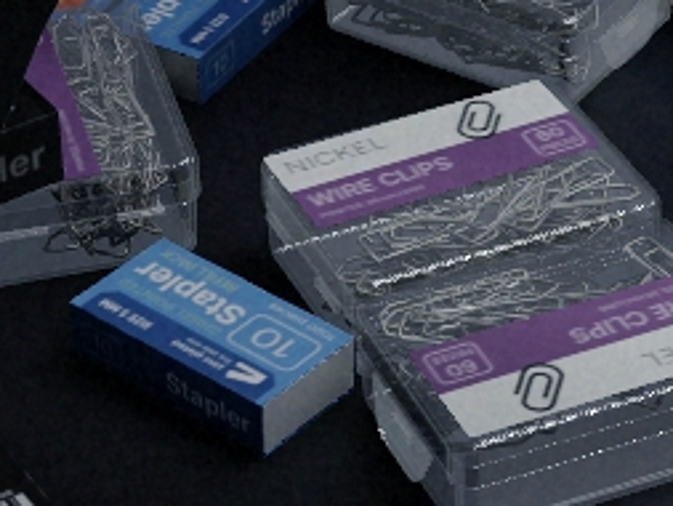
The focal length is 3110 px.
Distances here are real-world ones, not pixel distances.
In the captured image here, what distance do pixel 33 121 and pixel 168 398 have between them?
0.15m

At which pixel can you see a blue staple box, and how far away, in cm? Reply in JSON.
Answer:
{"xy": [251, 376], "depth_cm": 59.0}

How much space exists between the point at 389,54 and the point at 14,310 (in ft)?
0.39

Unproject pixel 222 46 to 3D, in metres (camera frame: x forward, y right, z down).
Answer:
(0.686, -0.025, -0.045)

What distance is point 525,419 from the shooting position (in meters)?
0.56

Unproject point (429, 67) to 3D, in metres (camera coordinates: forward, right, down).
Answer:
(0.697, 0.021, -0.041)

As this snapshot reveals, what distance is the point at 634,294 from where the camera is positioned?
589mm

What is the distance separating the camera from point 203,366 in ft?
1.94

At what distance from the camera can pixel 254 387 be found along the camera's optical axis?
587 mm

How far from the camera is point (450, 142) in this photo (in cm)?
63.0

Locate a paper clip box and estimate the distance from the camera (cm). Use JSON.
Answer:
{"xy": [323, 225], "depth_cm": 60.8}

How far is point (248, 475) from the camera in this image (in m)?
0.59

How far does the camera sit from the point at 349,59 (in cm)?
70.1

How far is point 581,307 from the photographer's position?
58.6cm
